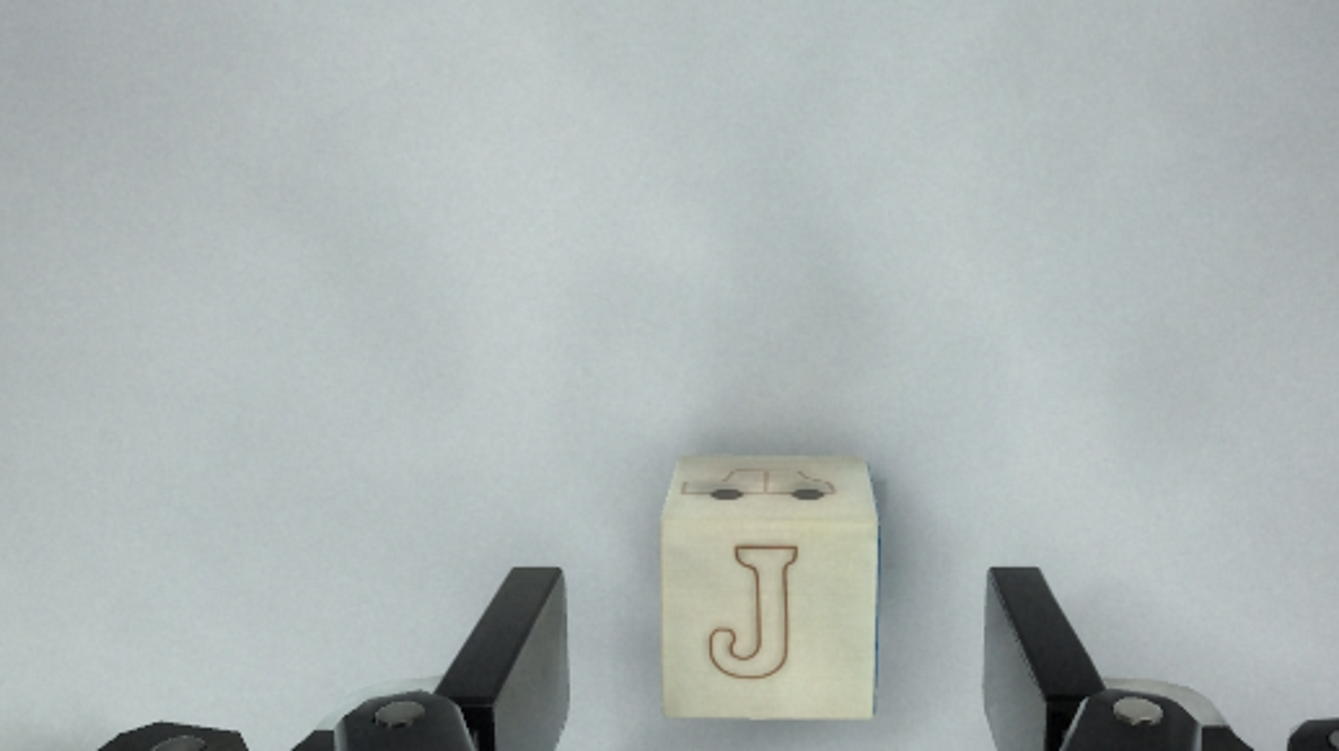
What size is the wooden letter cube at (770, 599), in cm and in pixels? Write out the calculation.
Real size ~ 3.9 cm
Endpoints: (770, 455), (770, 719)
Apparent size = 719 - 455 = 264 px
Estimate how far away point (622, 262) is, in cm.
18.9
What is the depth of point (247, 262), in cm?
18.8
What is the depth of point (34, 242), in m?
0.19
